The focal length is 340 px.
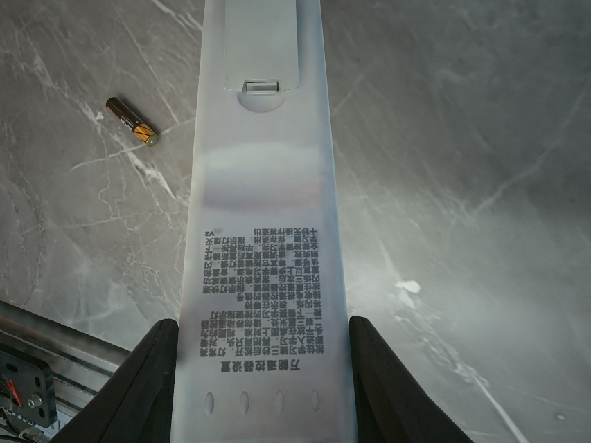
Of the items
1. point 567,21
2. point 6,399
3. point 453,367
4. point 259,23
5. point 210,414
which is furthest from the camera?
point 6,399

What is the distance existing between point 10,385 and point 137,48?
0.34m

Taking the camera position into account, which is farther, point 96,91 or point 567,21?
point 96,91

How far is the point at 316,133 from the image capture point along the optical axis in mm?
109

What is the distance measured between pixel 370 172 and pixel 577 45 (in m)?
0.10

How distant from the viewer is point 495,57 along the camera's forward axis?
0.16 m

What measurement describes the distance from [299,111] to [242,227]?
4.4 centimetres

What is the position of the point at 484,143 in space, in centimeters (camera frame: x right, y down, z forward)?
(9.5, -3.9, 17.2)

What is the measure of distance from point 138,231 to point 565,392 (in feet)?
0.95

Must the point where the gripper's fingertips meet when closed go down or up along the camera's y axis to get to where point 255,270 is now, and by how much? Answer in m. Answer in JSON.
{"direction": "up", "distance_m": 0.022}

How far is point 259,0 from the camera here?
12.2 centimetres

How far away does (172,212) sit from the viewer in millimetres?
247

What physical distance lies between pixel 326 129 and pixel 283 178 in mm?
23

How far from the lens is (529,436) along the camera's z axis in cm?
19.6

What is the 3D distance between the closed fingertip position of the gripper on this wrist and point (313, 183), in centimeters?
5.0

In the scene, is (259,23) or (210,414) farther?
(259,23)

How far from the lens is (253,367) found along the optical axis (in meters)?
0.09

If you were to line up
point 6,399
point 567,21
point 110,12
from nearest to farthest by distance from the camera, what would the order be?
point 567,21, point 110,12, point 6,399

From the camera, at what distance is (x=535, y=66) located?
15.9 cm

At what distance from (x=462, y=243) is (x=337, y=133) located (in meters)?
0.09

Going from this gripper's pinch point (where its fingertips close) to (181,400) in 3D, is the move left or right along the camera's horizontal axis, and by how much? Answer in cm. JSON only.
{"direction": "left", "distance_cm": 1.9}

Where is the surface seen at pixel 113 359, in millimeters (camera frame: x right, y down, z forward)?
(-171, 131, 316)

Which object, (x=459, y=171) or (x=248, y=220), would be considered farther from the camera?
(x=459, y=171)

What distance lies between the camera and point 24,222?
30.8cm

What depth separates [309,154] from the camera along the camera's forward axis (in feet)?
0.35

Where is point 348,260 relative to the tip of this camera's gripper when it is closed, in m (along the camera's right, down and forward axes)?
(0.042, -0.011, 0.109)

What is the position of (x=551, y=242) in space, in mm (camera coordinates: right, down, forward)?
(128, 11, 172)
